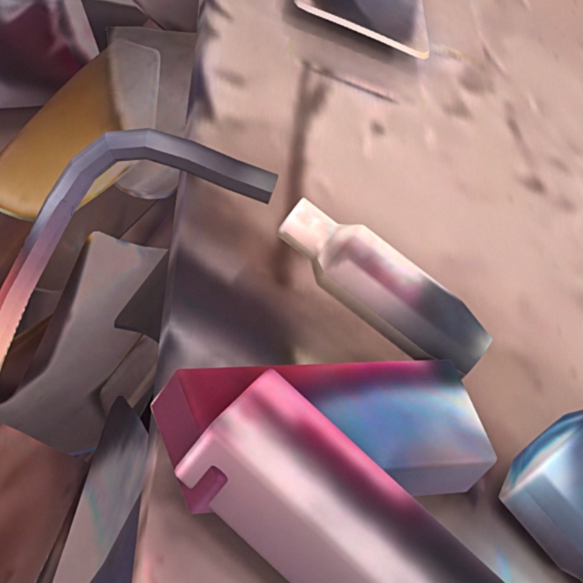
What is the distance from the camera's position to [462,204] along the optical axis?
625mm

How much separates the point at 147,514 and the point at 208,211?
0.344ft

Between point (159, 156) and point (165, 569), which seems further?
point (159, 156)

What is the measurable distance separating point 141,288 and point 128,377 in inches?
3.76

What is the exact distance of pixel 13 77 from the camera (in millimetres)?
1328

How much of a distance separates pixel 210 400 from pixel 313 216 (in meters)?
0.075

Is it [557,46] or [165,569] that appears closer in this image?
[165,569]

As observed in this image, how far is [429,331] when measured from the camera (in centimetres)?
53.3

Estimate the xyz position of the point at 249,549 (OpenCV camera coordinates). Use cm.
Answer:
(-1.0, 6.3, 50.6)

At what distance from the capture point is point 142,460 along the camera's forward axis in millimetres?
819

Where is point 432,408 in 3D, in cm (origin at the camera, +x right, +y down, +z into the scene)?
(3.5, 2.9, 51.6)

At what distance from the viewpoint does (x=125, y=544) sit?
61.9 cm

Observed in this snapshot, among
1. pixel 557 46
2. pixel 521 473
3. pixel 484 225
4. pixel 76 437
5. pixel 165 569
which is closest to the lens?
pixel 165 569

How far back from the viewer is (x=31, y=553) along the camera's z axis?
838 millimetres

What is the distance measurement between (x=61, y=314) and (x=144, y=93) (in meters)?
0.116

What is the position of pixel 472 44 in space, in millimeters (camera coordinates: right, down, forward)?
(60, -82, 681)

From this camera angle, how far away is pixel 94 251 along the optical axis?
1002 millimetres

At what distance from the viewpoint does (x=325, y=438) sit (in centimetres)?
47.8

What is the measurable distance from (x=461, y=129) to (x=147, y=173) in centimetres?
37.7

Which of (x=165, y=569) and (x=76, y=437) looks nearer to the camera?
(x=165, y=569)

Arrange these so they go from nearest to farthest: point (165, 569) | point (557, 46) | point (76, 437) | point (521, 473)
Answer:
1. point (165, 569)
2. point (521, 473)
3. point (557, 46)
4. point (76, 437)

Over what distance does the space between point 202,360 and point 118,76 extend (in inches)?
19.70

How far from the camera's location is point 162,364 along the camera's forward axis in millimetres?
533
